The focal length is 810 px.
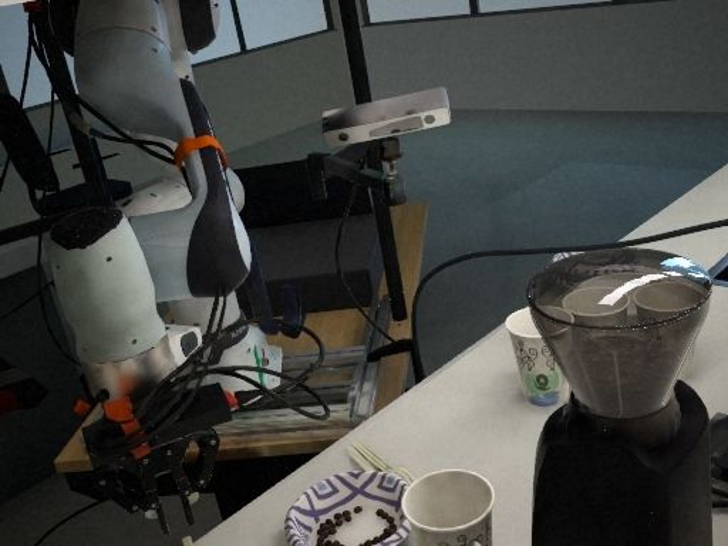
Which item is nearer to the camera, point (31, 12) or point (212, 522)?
point (31, 12)

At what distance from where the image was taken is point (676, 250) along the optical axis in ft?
4.845

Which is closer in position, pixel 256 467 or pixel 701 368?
pixel 701 368

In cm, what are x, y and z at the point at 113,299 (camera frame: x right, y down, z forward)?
(-23.2, 2.4, 74.5)

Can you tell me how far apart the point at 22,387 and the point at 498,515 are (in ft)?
3.656

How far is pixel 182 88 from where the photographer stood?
0.897 metres

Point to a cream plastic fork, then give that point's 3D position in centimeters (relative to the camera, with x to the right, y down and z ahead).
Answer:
(360, 448), at (-0.5, 23.0, 105.7)

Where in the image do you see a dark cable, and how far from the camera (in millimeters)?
(619, 245), 1088 millimeters

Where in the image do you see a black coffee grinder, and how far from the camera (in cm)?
[663, 469], 60.3 cm

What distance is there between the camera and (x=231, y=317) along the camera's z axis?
4.351 ft

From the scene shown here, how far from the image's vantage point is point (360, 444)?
3.500ft

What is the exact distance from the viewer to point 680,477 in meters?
0.615

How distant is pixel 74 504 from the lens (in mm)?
2606

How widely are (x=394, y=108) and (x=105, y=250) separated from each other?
0.498 meters

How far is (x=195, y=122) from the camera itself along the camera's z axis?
881 mm

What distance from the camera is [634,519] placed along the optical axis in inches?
24.38

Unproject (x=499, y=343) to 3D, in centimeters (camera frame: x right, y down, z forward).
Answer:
(21.3, 11.0, 126.5)

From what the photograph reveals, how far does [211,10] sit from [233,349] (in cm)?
54.7

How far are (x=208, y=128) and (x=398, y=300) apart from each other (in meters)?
0.833

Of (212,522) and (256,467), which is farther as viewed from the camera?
(212,522)

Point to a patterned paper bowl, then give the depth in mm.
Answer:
(344, 484), 952 mm
